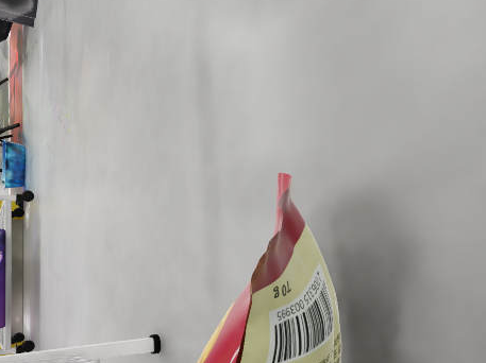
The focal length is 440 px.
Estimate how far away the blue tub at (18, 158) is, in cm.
177.0
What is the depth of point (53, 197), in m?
1.17
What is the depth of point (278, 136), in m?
0.31
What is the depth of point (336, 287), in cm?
25.8
